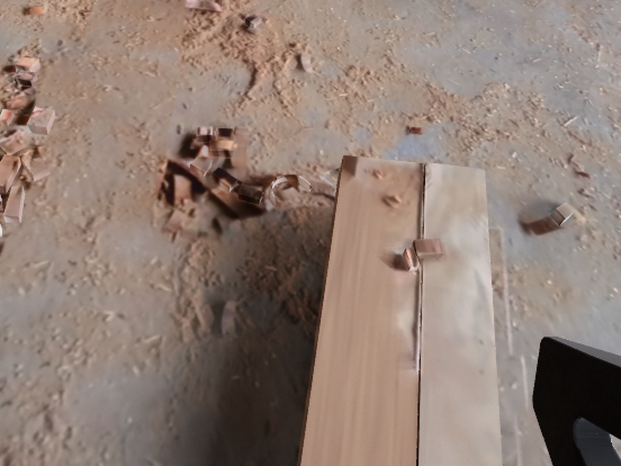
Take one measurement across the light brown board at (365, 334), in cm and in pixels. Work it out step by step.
True size ≈ 10.1 cm
Edge pixels: (316, 332), (419, 337)
Size in pixels = √((419 − 316)² + (337 − 332)²) = 103 px
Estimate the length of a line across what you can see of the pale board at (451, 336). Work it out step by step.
True size ≈ 7.7 cm
Edge pixels: (419, 336), (494, 336)
Size in pixels = 494 − 419 = 75 px
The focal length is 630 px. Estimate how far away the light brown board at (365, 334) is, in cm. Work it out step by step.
Depth = focal length × true size ÷ size in pixels = 630 × 10.1 ÷ 103 = 61.8 cm
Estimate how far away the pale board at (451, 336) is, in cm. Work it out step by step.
Depth = focal length × true size ÷ size in pixels = 630 × 7.7 ÷ 75 = 64.7 cm
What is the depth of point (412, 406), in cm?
56.2
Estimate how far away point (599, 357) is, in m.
0.09
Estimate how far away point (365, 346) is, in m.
0.59
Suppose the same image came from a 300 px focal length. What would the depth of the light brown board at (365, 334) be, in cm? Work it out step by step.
Depth = focal length × true size ÷ size in pixels = 300 × 10.1 ÷ 103 = 29.4 cm
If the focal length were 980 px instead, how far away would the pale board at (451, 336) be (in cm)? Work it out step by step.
Depth = focal length × true size ÷ size in pixels = 980 × 7.7 ÷ 75 = 100.6 cm
